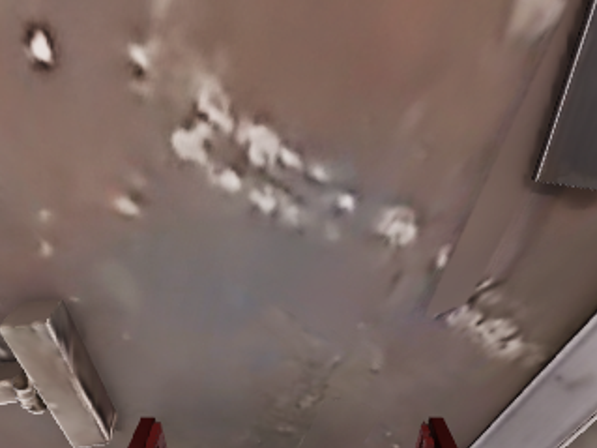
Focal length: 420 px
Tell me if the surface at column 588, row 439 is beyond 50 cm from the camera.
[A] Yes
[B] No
[B]
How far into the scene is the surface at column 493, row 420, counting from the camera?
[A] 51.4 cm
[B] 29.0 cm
[B]
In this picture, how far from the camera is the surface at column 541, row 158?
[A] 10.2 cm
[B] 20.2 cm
[B]
